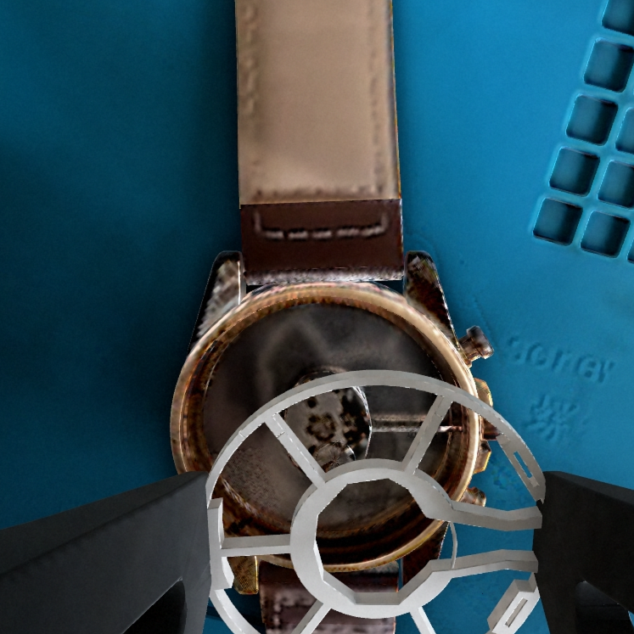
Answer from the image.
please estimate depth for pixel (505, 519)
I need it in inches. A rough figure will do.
~3 in
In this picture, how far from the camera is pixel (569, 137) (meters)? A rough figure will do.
~0.09 m
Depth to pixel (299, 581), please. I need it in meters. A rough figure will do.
~0.11 m
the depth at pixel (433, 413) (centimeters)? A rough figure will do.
~8 cm
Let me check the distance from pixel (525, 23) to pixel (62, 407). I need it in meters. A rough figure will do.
~0.10 m
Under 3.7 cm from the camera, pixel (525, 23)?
nope
